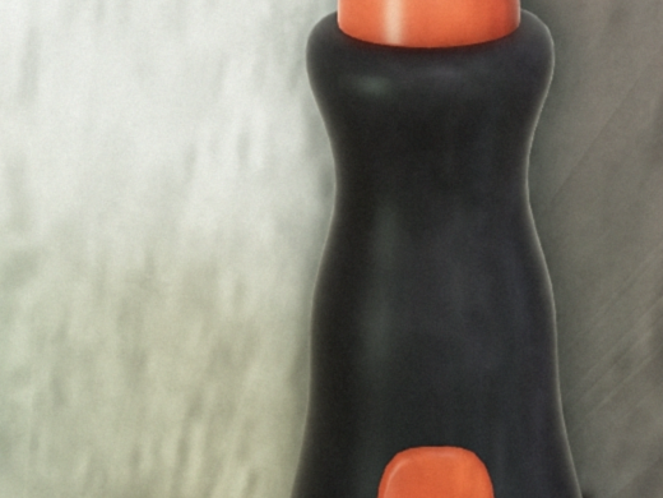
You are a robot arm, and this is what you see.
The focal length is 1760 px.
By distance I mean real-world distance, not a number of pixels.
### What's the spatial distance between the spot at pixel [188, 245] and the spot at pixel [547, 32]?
4.2 centimeters

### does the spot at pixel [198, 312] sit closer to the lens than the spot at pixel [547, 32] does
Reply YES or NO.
NO

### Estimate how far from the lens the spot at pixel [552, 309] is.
15.4 centimeters

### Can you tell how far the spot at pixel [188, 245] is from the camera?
16.8 centimeters

